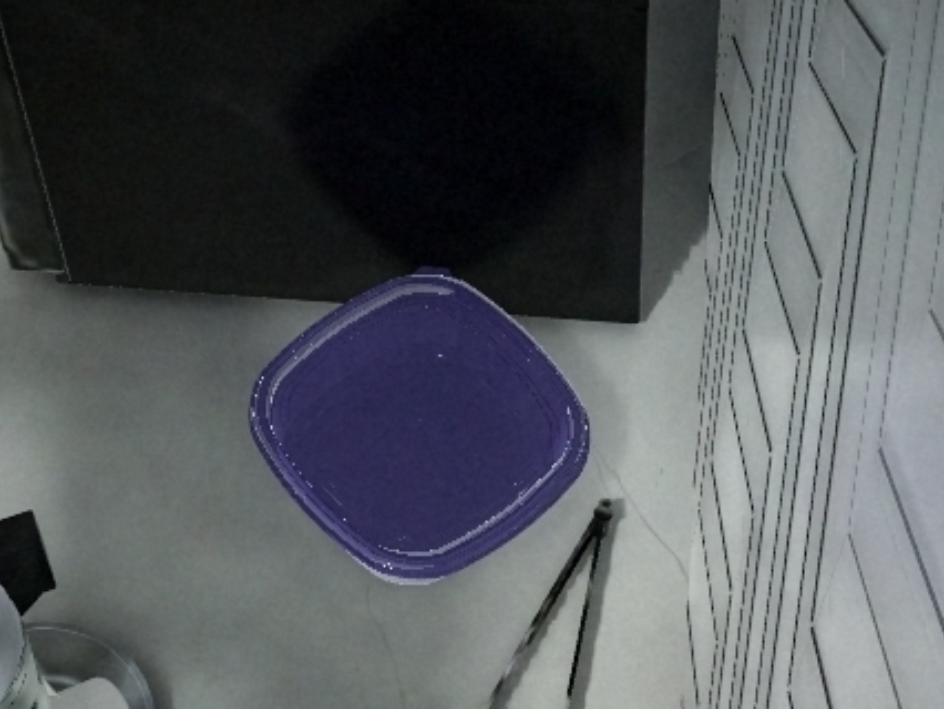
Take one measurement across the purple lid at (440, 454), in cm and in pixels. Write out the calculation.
Actual size ~ 17.9 cm
Opposite edges: (326, 316), (511, 539)
Size in pixels = sqrt((511 - 326)**2 + (539 - 316)**2) = 290 px
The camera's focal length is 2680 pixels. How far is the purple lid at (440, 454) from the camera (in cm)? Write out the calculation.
Depth = focal length * actual size / size in pixels = 2680 * 17.9 / 290 = 165.4 cm
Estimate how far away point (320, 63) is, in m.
1.45
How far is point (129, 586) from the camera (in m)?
1.58
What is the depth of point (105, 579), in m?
1.58
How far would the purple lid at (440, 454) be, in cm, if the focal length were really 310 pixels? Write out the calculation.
Depth = focal length * actual size / size in pixels = 310 * 17.9 / 290 = 19.1 cm
